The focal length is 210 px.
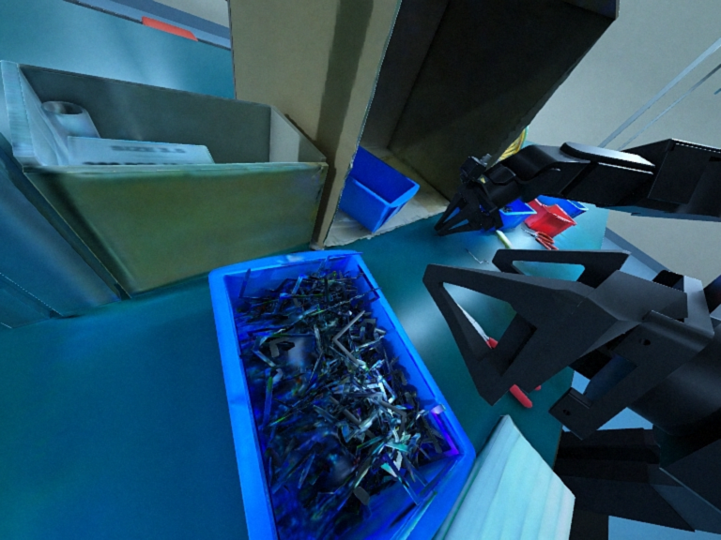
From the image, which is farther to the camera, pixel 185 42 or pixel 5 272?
pixel 185 42

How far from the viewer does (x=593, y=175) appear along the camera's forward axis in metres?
0.350

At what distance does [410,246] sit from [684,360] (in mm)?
326

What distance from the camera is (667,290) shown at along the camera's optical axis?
91mm

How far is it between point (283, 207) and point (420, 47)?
0.549 meters

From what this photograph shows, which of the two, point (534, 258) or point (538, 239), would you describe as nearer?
point (534, 258)

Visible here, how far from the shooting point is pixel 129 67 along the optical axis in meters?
0.426

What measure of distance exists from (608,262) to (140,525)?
335mm

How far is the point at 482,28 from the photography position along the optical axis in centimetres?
41.7

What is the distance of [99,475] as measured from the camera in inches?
4.93

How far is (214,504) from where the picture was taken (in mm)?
133

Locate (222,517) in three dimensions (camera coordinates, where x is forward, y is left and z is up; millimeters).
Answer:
(131, 86, -155)

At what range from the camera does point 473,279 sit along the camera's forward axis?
0.112m

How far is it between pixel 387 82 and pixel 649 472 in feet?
3.229

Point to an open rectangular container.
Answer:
[148, 236]

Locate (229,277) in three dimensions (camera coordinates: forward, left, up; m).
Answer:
(0.166, 0.104, -0.006)

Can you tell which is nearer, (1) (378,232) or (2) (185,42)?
(1) (378,232)

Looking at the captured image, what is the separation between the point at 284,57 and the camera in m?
0.226
